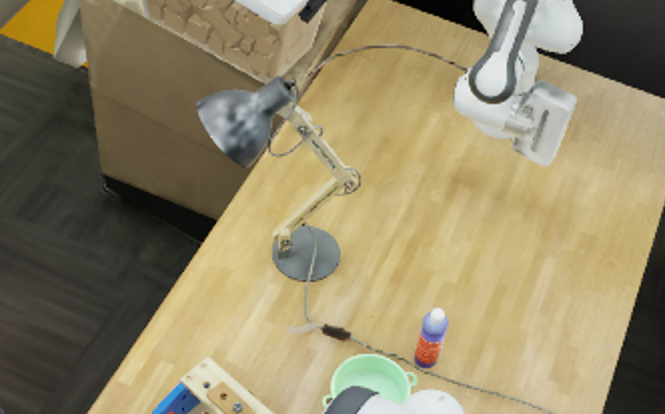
**The surface at (15, 413) is how far from the camera?**
Maybe 3.00 m.

**Can you tell how far the desk lamp seen at (231, 115) is from the camera?**
2.06 m, roughly.

**Tell me how far into the scene the surface at (147, 69) sits, measured from the camera.**
Around 2.94 m.

**How far away from the viewer does the surface at (227, 151) sit?**
2.07 m or so.

**2 m — is the surface at (63, 289) closer than that to the camera?**
no

**How far off is the surface at (439, 363) from whoever took this picture?**
2.31 m from the camera.

**Depth estimate for the surface at (119, 113), please.**
Approximately 3.15 m.

**How far from the camera would you say the surface at (619, 179) is?**
That's 2.68 m.

